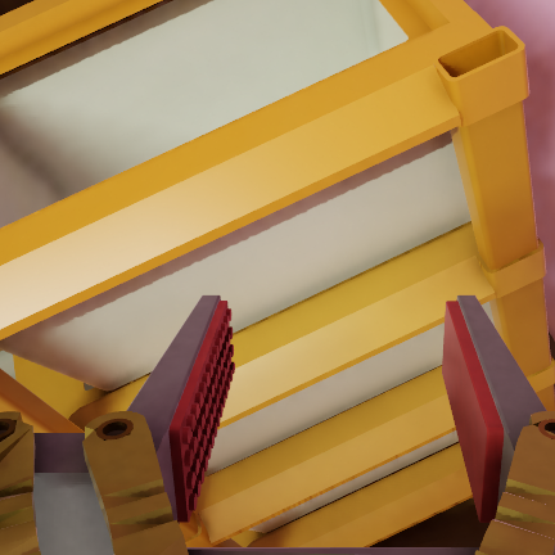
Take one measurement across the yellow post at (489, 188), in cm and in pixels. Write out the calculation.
Actual size ≈ 3.5 cm
Opposite edges: (465, 195), (531, 179)
Size in the image = sqrt((531 - 465)^2 + (195 - 179)^2) = 68 px
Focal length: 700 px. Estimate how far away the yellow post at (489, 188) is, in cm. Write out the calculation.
Depth = focal length * actual size / size in the image = 700 * 3.5 / 68 = 36.0 cm
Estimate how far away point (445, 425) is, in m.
0.529
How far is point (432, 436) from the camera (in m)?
0.529
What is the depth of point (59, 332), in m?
0.381
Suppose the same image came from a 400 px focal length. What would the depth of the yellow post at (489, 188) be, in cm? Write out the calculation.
Depth = focal length * actual size / size in the image = 400 * 3.5 / 68 = 20.6 cm
